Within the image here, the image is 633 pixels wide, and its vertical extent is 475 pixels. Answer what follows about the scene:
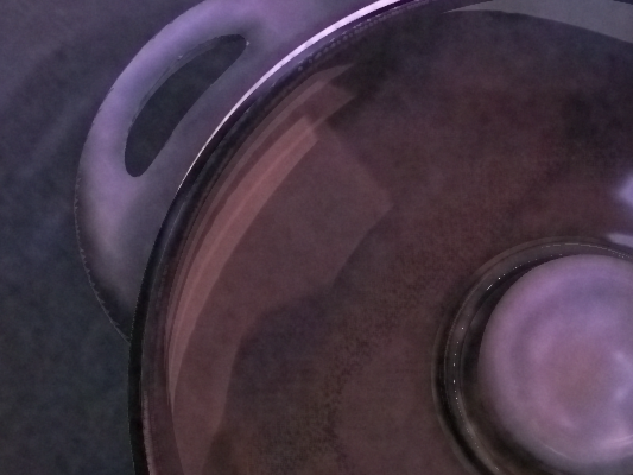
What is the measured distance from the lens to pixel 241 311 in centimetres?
23.0

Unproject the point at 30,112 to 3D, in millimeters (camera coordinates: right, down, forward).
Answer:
(-49, -22, 305)

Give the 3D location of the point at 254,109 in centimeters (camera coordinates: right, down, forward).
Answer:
(-0.8, -1.7, 24.0)

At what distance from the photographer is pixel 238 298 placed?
23.1 centimetres

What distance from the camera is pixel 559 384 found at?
213 mm

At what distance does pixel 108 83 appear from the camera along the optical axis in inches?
12.05

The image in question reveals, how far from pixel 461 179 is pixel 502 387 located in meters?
0.032

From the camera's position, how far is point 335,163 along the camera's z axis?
235 mm

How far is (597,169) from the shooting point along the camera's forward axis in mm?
235

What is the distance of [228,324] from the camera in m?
0.230

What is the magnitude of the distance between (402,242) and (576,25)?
0.128 feet

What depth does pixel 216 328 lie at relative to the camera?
230 mm

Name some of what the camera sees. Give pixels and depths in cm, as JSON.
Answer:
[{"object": "pot lid", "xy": [412, 233], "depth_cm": 23.2}]
